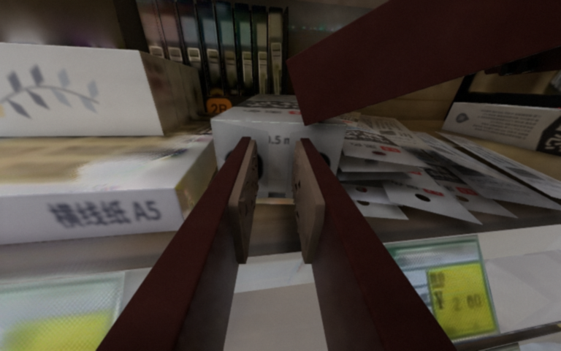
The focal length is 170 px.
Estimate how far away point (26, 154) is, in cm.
8.4
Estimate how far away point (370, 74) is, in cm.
5.0
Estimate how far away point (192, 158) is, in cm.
8.7
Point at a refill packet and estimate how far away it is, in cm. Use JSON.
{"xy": [359, 136], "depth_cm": 10.9}
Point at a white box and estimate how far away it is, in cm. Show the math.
Location: (121, 87)
Edges: (89, 47), (89, 135)
Span in pixels = 135 - 47 = 88 px
Real span ~ 5.4 cm
Distance from the camera = focal length * real span / span in pixels = 170 * 5.4 / 88 = 10.4 cm
